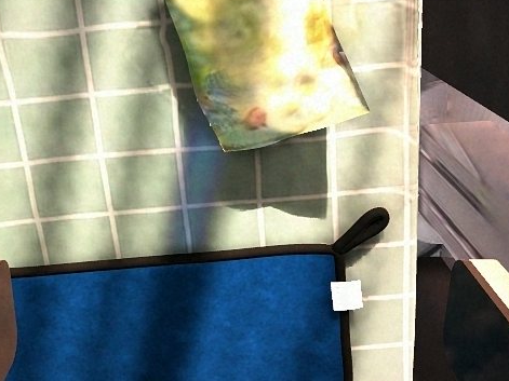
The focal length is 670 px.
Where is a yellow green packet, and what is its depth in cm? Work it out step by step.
Location: (244, 94)
Edge pixels: (190, 77), (334, 30)
Size in the image = sqrt((334 - 190)**2 + (77 - 30)**2) = 151 px
Physical size ~ 8.5 cm
Depth = focal length * physical size / size in the image = 670 * 8.5 / 151 = 37.7 cm
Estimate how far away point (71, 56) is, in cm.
39.2
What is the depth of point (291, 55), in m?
0.37
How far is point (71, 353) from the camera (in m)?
0.46
